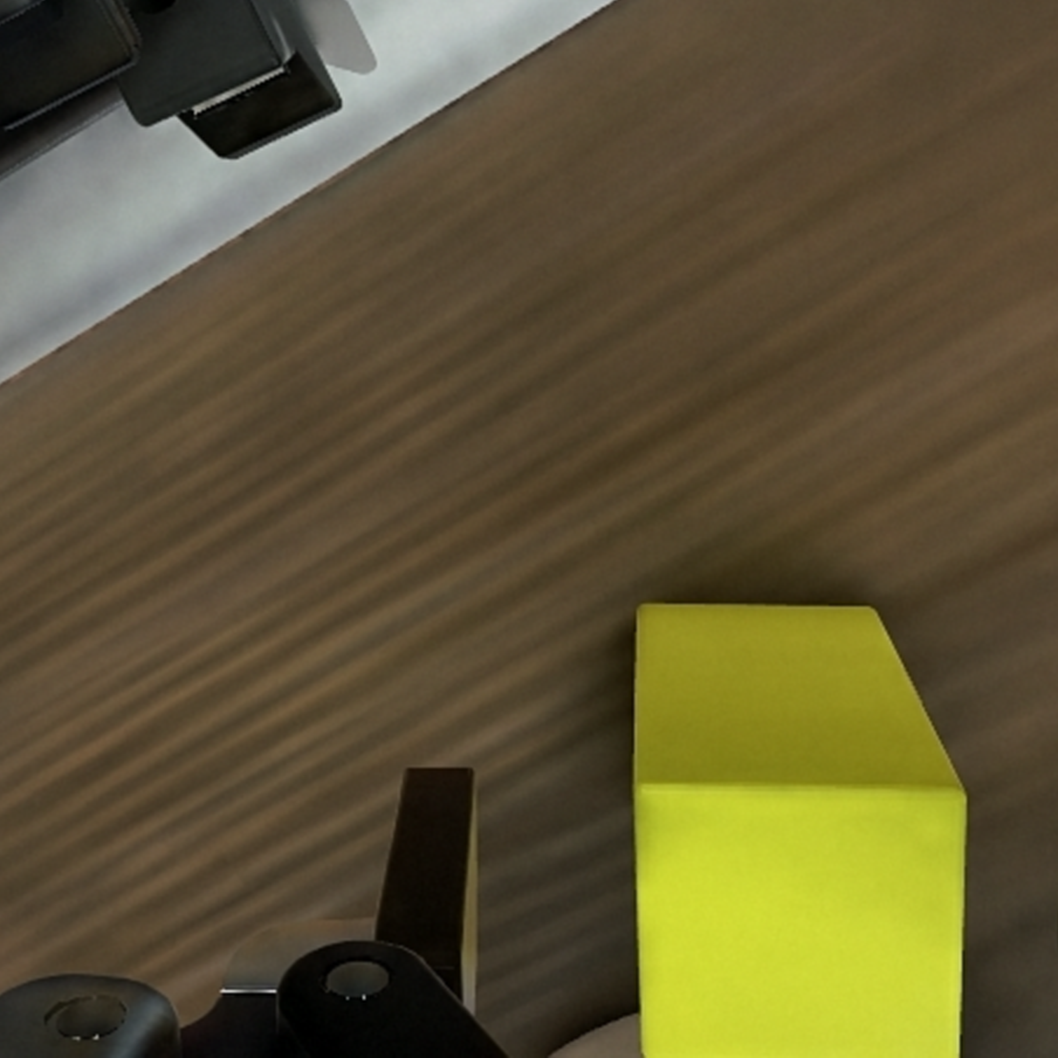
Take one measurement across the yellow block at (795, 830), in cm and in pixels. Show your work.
Real span: about 3.1 cm
Edges: (634, 830), (966, 830)
Span in pixels = 966 - 634 = 332 px
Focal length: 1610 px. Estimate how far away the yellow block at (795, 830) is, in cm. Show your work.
Distance from the camera = focal length * real span / span in pixels = 1610 * 3.1 / 332 = 15.0 cm
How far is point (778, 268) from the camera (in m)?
0.20
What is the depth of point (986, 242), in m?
0.20
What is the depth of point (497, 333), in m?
0.20
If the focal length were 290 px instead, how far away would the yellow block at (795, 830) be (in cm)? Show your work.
Distance from the camera = focal length * real span / span in pixels = 290 * 3.1 / 332 = 2.7 cm
